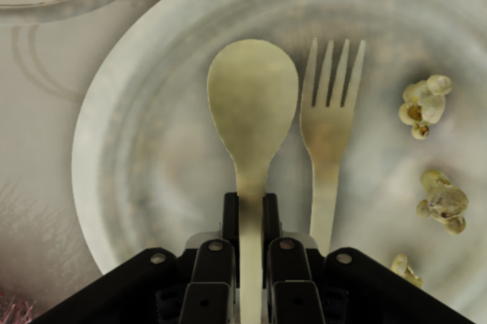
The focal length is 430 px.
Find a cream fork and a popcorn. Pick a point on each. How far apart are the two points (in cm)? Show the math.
Cream fork: pixel (330, 140), depth: about 19.1 cm
Popcorn: pixel (417, 108), depth: about 17.9 cm
Difference across the image: about 3.6 cm
Depth difference = 19.1 - 17.9 = 1.2 cm
Total distance = sqrt(difference across the image^2 + depth difference^2) = sqrt(3.6^2 + 1.2^2) = 3.8 cm
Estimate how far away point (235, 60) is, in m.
0.161
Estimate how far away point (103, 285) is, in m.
0.122
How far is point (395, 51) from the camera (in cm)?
18.1
